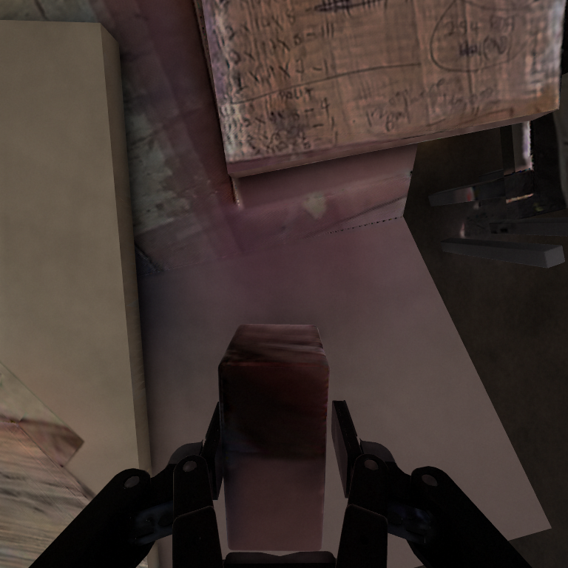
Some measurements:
distance camera the pinkish block located at (286, 476)
Write numbers in words.

Twelve centimetres.

distance camera point (217, 497)
Write numbers in words.

Eleven centimetres.

distance camera point (485, 357)
Write numbers in words.

One hundred eleven centimetres.

distance camera point (496, 283)
Write numbers in words.

One hundred five centimetres.

